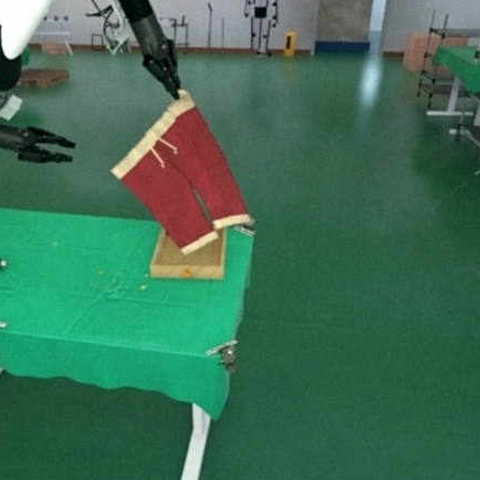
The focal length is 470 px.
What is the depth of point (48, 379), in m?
1.89
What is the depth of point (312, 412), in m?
1.74
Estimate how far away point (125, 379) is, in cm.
116.2
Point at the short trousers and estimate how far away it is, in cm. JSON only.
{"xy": [172, 201], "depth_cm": 125.2}
